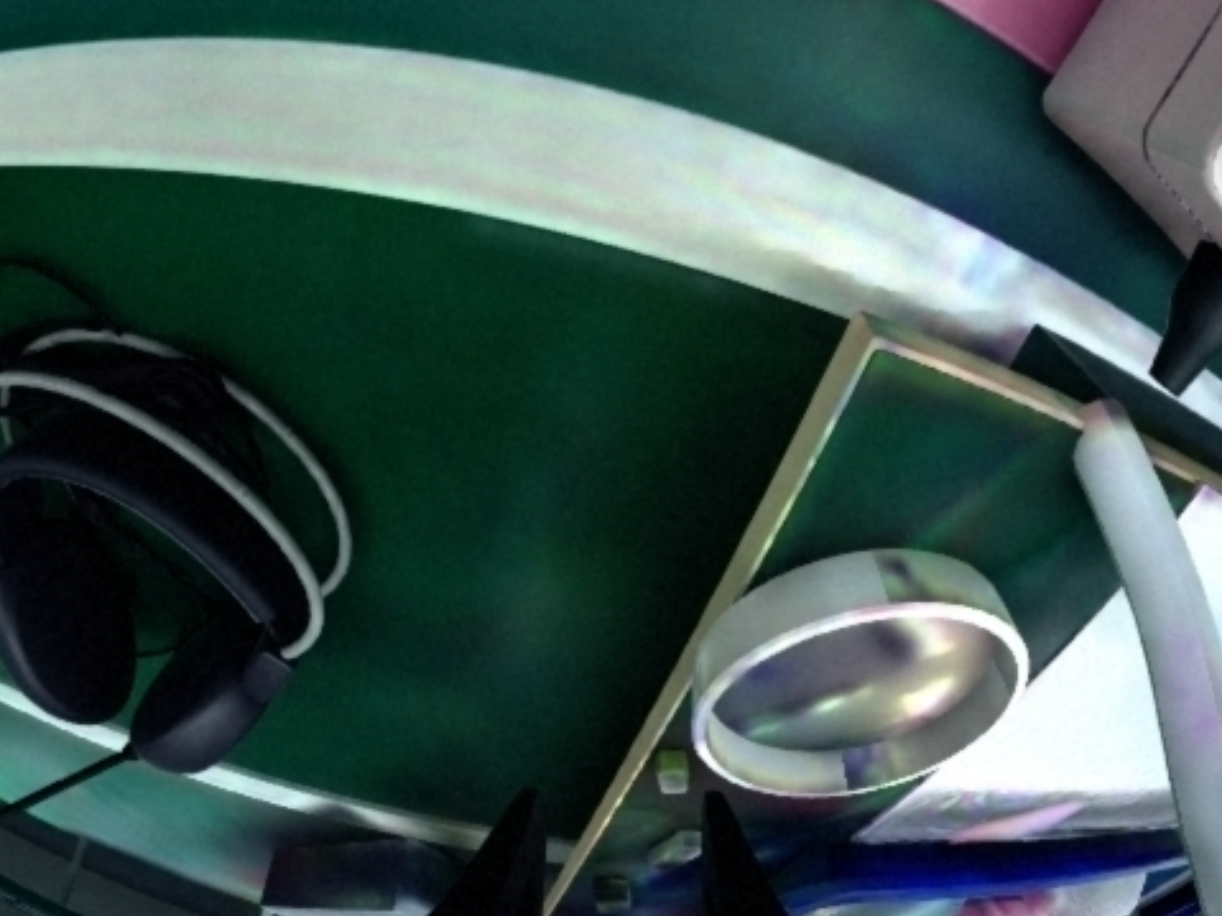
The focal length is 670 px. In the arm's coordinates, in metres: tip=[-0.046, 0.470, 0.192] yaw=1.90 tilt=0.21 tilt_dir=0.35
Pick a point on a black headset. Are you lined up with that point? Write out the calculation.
Black headset: at (85, 631)
Spot straight below the gripper: (634, 422)
Gap right in the picture ≈ -0.243 m
Gap up in the picture ≈ -0.065 m
Picture right, in the arm's axes = (cos(yaw), sin(yaw)) = (cos(1.90), sin(1.90)) = (-0.323, 0.946)
Picture up, in the arm's axes = (-sin(yaw), cos(yaw)) = (-0.946, -0.323)
Move = gap right · picture right + gap up · picture up = -0.243 · (-0.323, 0.946) + (-0.065) · (-0.946, -0.323) = (0.140, -0.209) m
Target = tip + move = (-0.046, 0.470) + (0.140, -0.209) = (0.094, 0.261) m
Length of the move = √(0.140² + (-0.209)²) = 0.252 m
Lined up (within 0.02 m)? 0.252 ≥ 0.02, so no
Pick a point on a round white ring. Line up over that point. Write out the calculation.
Round white ring: at (894, 659)
Spot straight below the gripper: (634, 422)
Gap right in the picture ≈ 0.072 m
Gap up in the picture ≈ -0.030 m
Picture right, in the arm's axes = (cos(yaw), sin(yaw)) = (cos(1.90), sin(1.90)) = (-0.323, 0.946)
Picture up, in the arm's axes = (-sin(yaw), cos(yaw)) = (-0.946, -0.323)
Move = gap right · picture right + gap up · picture up = 0.072 · (-0.323, 0.946) + (-0.030) · (-0.946, -0.323) = (0.005, 0.078) m
Target = tip + move = (-0.046, 0.470) + (0.005, 0.078) = (-0.041, 0.548) m
Length of the move = √(0.005² + 0.078²) = 0.078 m
Lined up already (within 0.02 m)? 0.078 ≥ 0.02, so no
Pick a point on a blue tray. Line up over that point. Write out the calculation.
Blue tray: at (853, 866)
Spot straight below the gripper: (634, 422)
Gap right in the picture ≈ 0.095 m
Gap up in the picture ≈ -0.177 m
Picture right, in the arm's axes = (cos(yaw), sin(yaw)) = (cos(1.90), sin(1.90)) = (-0.323, 0.946)
Picture up, in the arm's axes = (-sin(yaw), cos(yaw)) = (-0.946, -0.323)
Move = gap right · picture right + gap up · picture up = 0.095 · (-0.323, 0.946) + (-0.177) · (-0.946, -0.323) = (0.137, 0.147) m
Target = tip + move = (-0.046, 0.470) + (0.137, 0.147) = (0.091, 0.617) m
Length of the move = √(0.137² + 0.147²) = 0.201 m
Lined up already (within 0.02 m)? 0.201 ≥ 0.02, so no
